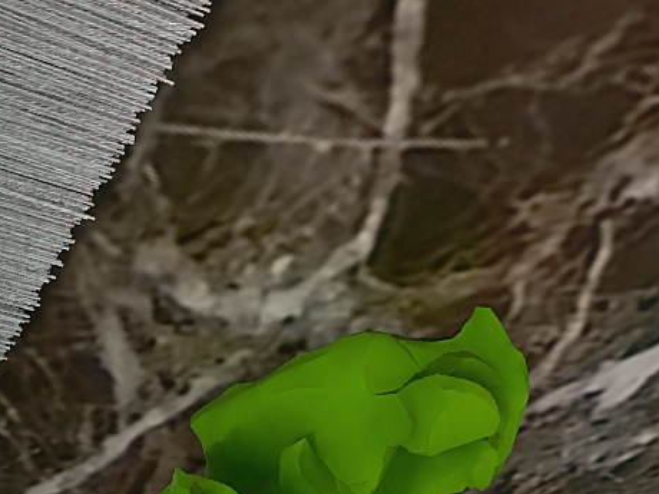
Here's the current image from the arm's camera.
Q1. What depth does the camera see the surface at (131, 325) at?
A1. 13.5 centimetres

Q2. Next, the distance between the surface at (149, 229) and the surface at (631, 45).
A2. 6.2 centimetres

Q3. Which of the surface at (552, 328) and the surface at (168, 194) is at the front, depth-wise?
A3. The surface at (168, 194)

Q4. Need to know how much deeper the surface at (149, 229) is than the surface at (5, 10).
A4. 3.0 centimetres

Q5. What's the range from the camera to the surface at (563, 145)?
A5. 12.1 centimetres

